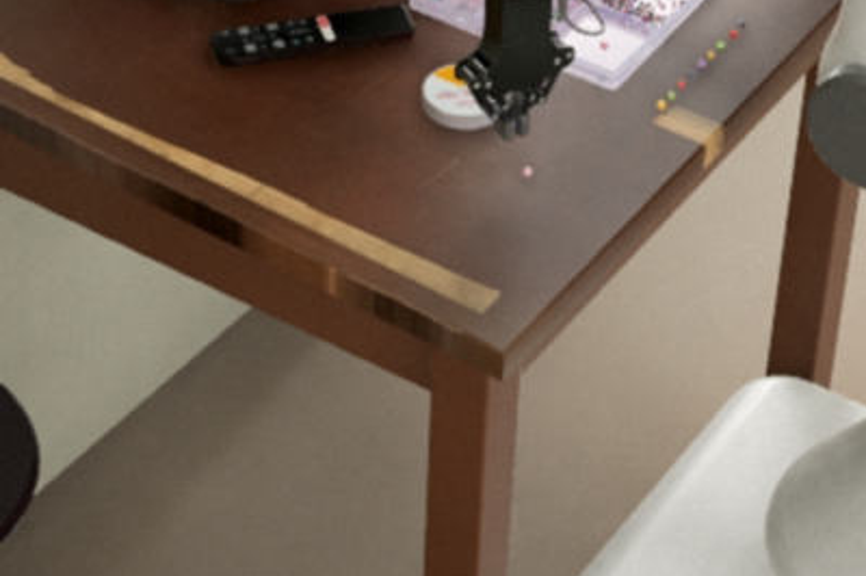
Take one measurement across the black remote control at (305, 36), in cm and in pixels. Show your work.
True size ~ 16.1 cm
Opposite edges: (212, 50), (411, 21)
Apparent size = sqrt((411 - 212)**2 + (50 - 21)**2) = 201 px
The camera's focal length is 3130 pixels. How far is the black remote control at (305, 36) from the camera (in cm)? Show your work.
Depth = focal length * true size / apparent size = 3130 * 16.1 / 201 = 250.7 cm
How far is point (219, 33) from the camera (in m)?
2.459
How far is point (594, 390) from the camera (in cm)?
331.1
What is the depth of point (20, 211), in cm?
292.0
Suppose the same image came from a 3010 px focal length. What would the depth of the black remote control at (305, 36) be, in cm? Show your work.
Depth = focal length * true size / apparent size = 3010 * 16.1 / 201 = 241.1 cm
